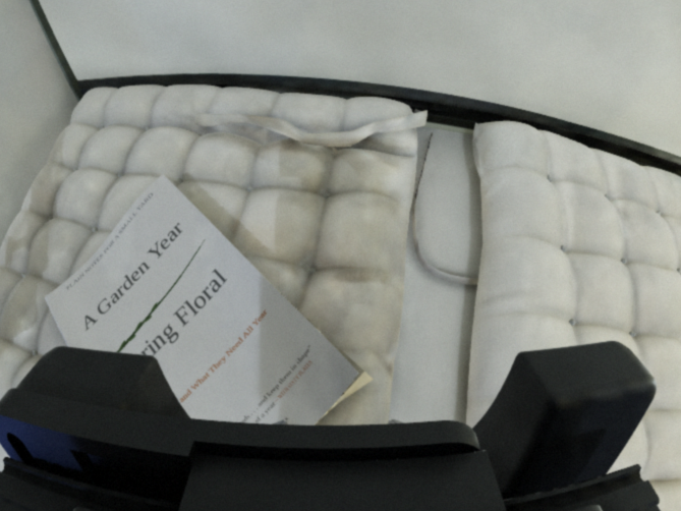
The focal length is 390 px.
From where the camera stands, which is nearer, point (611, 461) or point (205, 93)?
point (611, 461)

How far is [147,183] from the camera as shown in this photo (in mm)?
322

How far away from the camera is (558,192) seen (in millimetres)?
322

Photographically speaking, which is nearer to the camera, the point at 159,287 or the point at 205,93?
the point at 159,287

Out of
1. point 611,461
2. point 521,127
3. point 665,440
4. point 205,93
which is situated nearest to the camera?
point 611,461

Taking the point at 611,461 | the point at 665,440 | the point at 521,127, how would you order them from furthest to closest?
the point at 521,127
the point at 665,440
the point at 611,461

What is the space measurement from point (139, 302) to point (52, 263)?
0.123 m

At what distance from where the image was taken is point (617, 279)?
0.272m

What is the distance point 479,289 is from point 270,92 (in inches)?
10.94

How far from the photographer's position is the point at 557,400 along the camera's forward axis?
3.9 centimetres

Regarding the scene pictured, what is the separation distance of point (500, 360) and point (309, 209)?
7.19 inches

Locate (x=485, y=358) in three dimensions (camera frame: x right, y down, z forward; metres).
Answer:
(0.104, 0.074, 0.263)

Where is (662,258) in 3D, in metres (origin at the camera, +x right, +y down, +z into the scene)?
(0.304, 0.004, 0.285)

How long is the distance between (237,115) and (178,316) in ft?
0.662

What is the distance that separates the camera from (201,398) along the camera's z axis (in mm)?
218

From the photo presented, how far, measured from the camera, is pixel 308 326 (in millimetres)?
220

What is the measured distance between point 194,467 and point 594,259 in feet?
1.136

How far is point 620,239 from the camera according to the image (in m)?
0.297

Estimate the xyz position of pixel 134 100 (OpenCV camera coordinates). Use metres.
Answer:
(-0.223, -0.168, 0.364)

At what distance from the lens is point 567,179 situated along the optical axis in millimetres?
329

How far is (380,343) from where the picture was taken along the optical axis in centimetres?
26.0

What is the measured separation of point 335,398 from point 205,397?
8.0 cm

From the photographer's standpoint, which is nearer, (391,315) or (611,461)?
(611,461)
